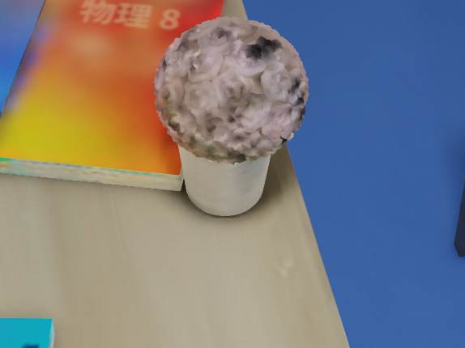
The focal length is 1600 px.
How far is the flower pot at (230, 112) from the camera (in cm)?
124.9
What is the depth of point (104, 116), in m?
1.37
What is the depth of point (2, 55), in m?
1.41
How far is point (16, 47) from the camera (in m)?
1.41
